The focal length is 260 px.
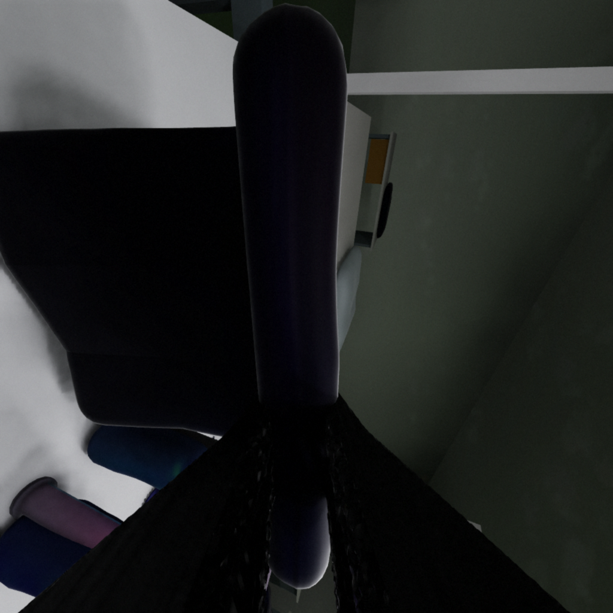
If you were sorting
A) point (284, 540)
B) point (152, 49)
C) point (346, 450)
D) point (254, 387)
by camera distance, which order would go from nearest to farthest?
point (346, 450)
point (284, 540)
point (254, 387)
point (152, 49)

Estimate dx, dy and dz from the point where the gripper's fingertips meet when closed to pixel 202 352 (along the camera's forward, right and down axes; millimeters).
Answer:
(49, -57, -8)

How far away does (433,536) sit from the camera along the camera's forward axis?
1.41 inches

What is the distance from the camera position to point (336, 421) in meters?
0.067

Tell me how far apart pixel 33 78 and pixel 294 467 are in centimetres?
23.6

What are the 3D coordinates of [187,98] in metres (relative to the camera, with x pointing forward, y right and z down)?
(0.239, -0.109, -0.190)

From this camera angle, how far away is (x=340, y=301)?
109.1 centimetres

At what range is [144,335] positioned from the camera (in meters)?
0.151

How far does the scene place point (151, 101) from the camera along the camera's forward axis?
209 mm

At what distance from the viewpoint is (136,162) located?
0.371ft

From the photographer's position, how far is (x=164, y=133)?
0.112 meters

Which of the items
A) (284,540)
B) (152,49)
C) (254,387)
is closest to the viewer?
(284,540)

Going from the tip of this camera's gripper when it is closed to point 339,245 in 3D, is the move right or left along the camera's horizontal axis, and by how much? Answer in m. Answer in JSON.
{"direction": "right", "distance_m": 0.138}

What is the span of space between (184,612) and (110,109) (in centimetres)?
26.0

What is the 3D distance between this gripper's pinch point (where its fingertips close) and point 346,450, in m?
0.046

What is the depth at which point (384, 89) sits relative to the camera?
0.347 m

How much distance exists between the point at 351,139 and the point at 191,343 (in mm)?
952

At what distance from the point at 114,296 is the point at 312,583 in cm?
15.2

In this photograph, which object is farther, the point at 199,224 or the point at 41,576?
the point at 41,576

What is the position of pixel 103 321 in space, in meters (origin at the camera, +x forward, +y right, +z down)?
(0.148, -0.114, 0.008)

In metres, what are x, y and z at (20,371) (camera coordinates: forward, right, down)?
(0.165, -0.180, 0.041)

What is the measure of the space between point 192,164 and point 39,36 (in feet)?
0.433

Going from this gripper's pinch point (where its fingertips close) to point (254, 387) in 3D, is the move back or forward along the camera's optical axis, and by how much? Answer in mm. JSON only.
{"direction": "forward", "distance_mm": 51}

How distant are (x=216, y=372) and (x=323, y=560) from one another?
0.326 ft

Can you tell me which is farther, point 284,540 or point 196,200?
point 196,200

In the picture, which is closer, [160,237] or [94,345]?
[160,237]

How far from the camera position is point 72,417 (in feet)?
0.660
